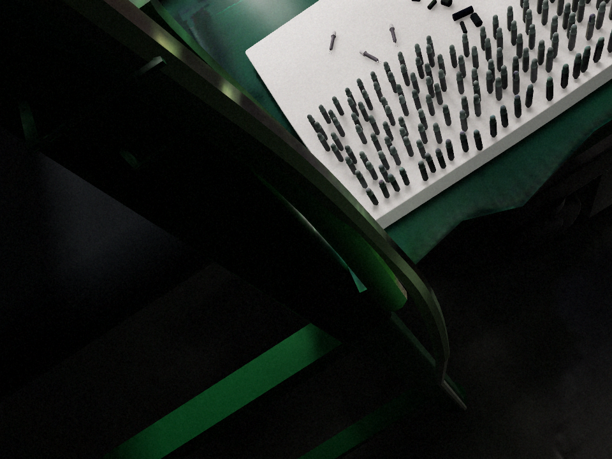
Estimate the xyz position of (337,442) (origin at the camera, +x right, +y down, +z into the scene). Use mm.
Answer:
(52, 348, 726)

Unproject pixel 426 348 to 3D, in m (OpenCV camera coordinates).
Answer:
(0.253, 0.249, 0.915)

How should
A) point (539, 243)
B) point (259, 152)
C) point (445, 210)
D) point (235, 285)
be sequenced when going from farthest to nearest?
point (235, 285), point (539, 243), point (445, 210), point (259, 152)

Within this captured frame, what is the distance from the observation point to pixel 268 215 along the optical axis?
7.67 inches

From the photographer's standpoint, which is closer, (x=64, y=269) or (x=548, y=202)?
(x=64, y=269)

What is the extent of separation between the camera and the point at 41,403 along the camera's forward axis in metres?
1.269

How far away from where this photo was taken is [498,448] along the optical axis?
2.582ft

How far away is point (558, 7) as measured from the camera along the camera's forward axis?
25.3 cm

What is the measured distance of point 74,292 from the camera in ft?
1.254

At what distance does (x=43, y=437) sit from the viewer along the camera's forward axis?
121.7 centimetres

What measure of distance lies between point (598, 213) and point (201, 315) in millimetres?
967

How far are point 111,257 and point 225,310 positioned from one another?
2.644 feet

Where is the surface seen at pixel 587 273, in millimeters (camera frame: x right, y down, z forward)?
(562, 87, 849)

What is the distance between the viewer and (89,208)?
0.410 meters

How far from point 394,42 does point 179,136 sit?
8.65 inches

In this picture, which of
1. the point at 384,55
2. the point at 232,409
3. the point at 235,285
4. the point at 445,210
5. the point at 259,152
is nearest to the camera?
the point at 259,152

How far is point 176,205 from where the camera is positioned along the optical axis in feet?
0.559

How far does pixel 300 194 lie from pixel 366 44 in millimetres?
190

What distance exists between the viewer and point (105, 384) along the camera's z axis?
1.212 meters

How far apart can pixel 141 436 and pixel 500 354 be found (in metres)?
0.699

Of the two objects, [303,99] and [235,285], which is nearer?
[303,99]

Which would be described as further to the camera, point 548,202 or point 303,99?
point 548,202

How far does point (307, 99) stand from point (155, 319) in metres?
1.066
